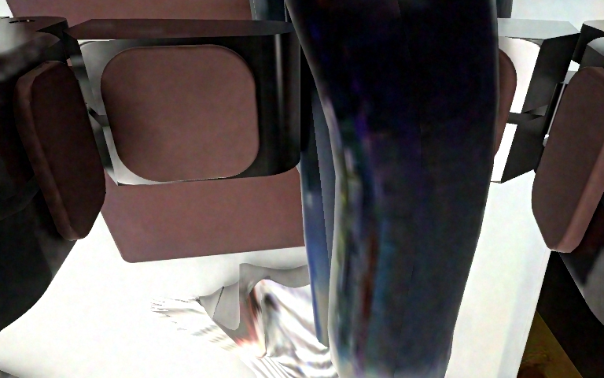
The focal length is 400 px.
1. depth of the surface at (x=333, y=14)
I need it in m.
0.058 meters
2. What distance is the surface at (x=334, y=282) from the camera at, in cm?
9.1 centimeters
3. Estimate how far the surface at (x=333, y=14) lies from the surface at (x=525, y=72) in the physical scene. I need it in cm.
4.7 centimeters
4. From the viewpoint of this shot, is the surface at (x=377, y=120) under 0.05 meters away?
no
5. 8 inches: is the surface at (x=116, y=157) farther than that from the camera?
no
